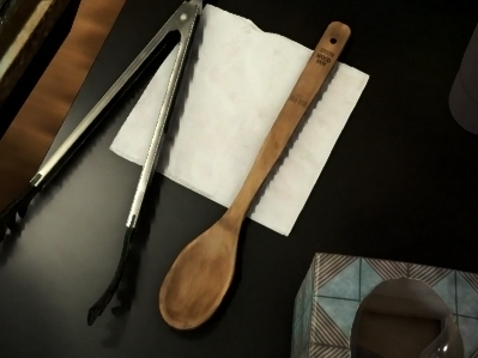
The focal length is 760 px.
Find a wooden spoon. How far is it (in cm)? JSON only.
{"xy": [217, 247], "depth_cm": 58.9}
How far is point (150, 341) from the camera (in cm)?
57.0
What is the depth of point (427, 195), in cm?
61.8
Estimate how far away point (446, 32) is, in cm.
68.4
